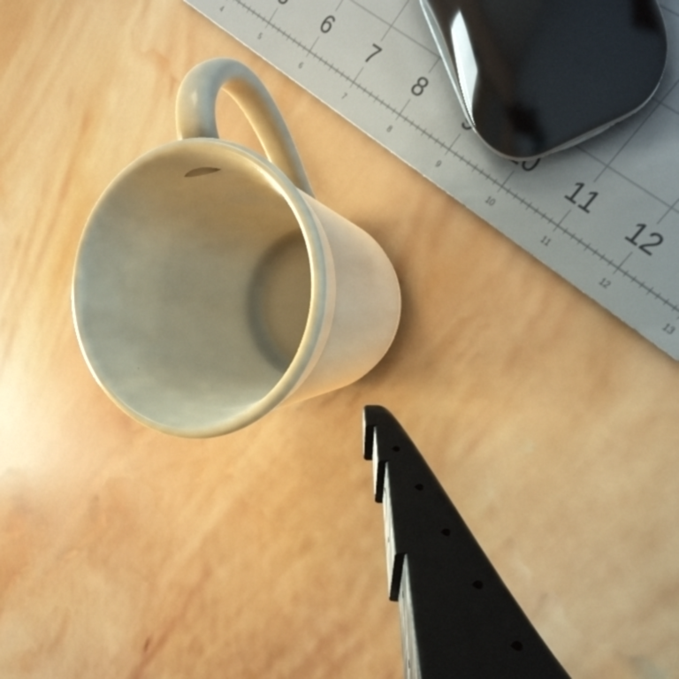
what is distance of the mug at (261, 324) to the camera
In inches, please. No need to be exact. 9
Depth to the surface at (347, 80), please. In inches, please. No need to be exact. 9
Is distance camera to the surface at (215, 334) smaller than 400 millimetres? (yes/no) yes
